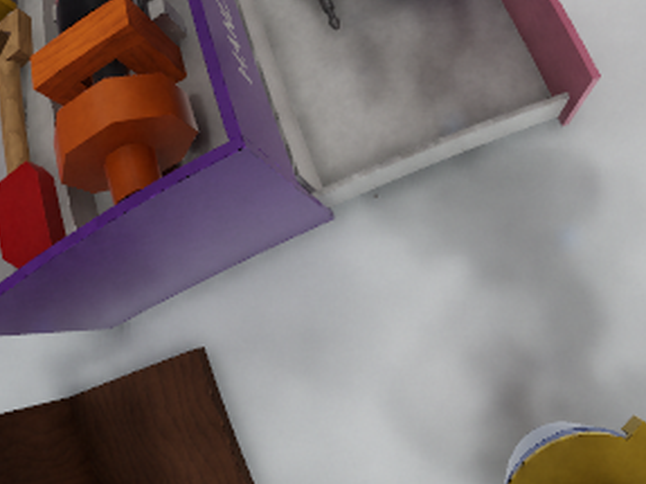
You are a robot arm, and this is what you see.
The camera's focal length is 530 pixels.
Input: Estimate the camera's range to the orange octagonal disc located at (140, 127).
A. 0.795 m
B. 0.367 m
C. 0.169 m
D. 0.078 m
Output: C. 0.169 m
Input: Camera distance of the spatula located at (32, 228)?
A. 0.185 m
B. 0.097 m
C. 0.051 m
Output: A. 0.185 m
Input: how far between the spatula located at (32, 228) and the orange octagonal disc located at (140, 127)
A. 0.021 m
B. 0.030 m
C. 0.043 m
D. 0.061 m
Output: D. 0.061 m
Input: For this image, determine the depth of the surface at (300, 449).
A. 0.249 m
B. 0.403 m
C. 0.651 m
Output: A. 0.249 m
Input: How far is the surface at (354, 266) from where the picture was taken?
A. 0.406 m
B. 0.652 m
C. 0.253 m
D. 1.045 m
Output: C. 0.253 m
